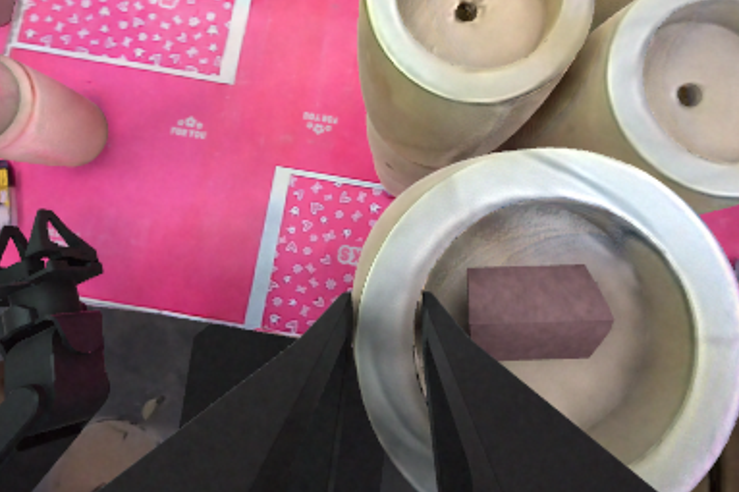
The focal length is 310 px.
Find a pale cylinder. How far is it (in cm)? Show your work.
Position in the image: (39, 132)
Endpoints: (23, 161), (52, 79)
Size in the image = √((52 − 23)² + (161 − 79)²) = 87 px
Physical size ≈ 13.0 cm
Distance = focal length × physical size ÷ size in the image = 310 × 13.0 ÷ 87 = 46.3 cm
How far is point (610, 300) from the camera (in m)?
0.115
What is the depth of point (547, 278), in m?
0.111
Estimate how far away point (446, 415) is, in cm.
8.4
